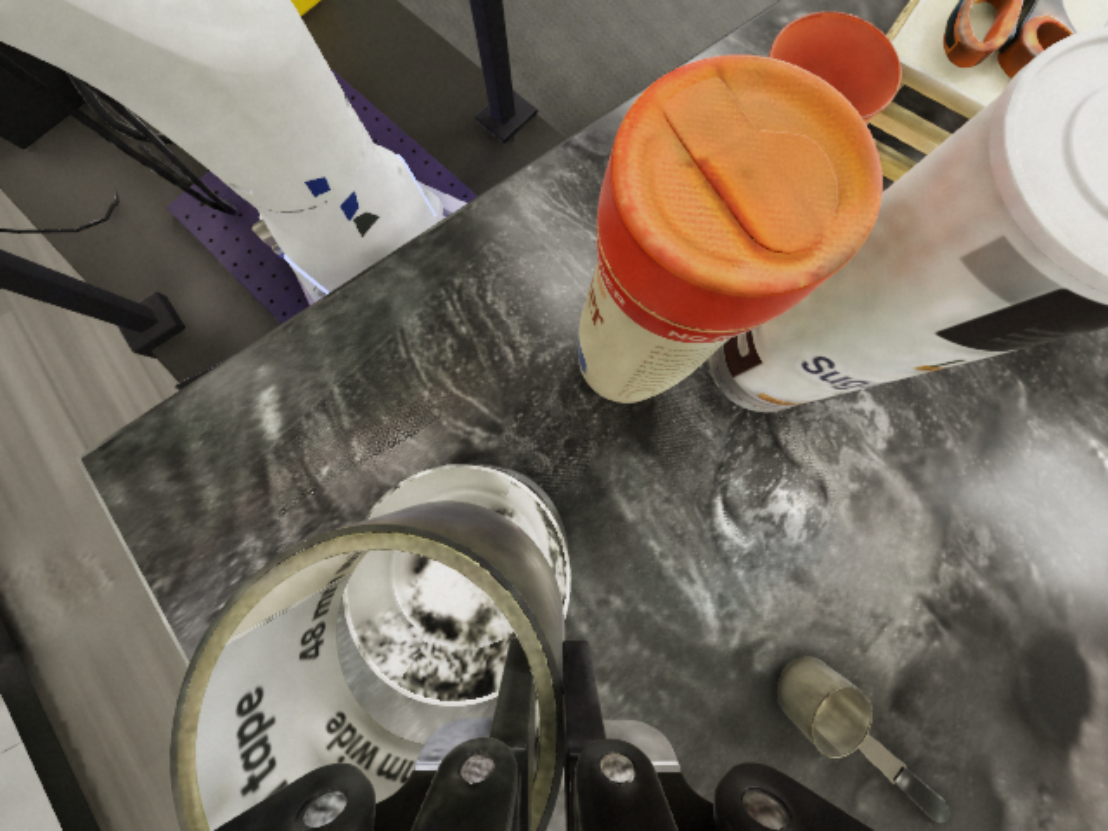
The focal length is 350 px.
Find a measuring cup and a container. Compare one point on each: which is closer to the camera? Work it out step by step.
Measuring cup: at (835, 721), depth ~ 21.2 cm
Container: at (719, 260), depth ~ 8.8 cm
Compare the depths: 8.8 < 21.2
Closer to the camera: container
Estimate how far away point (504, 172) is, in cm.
49.1
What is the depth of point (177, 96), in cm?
17.8
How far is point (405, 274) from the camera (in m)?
0.27
